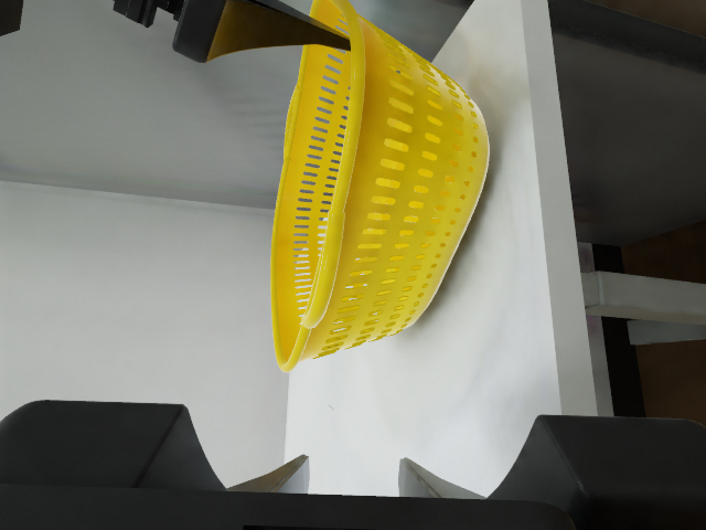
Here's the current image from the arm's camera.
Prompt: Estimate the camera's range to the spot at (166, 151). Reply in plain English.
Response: Looking through the camera, the spot at (166, 151) is about 56.1 centimeters away.

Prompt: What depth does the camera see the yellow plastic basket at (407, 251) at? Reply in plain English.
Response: The range from the camera to the yellow plastic basket at (407, 251) is 20.7 centimeters.

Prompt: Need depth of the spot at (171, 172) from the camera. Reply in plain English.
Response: The distance between the lens and the spot at (171, 172) is 61.9 centimeters.

